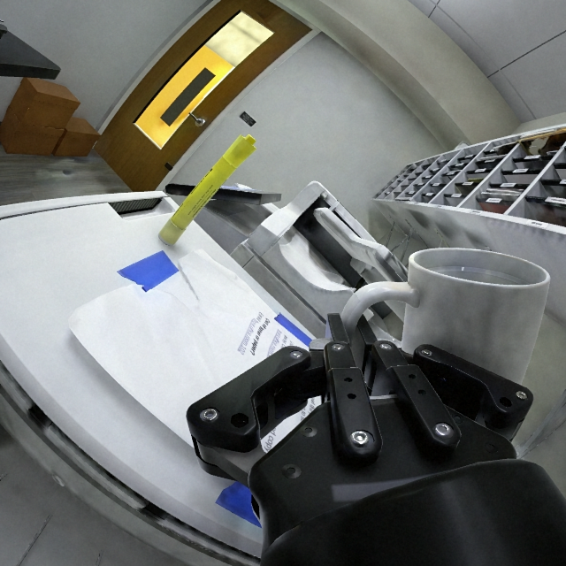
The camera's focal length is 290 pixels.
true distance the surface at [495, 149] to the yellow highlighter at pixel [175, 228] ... 105 cm.
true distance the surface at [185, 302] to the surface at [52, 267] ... 10 cm.
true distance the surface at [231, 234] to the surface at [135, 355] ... 39 cm.
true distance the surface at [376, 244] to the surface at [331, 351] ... 32 cm.
